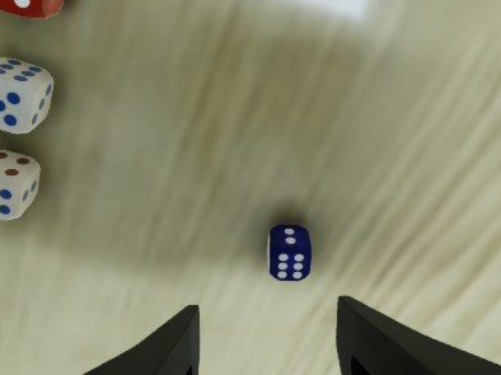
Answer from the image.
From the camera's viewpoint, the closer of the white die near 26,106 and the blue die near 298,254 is the white die.
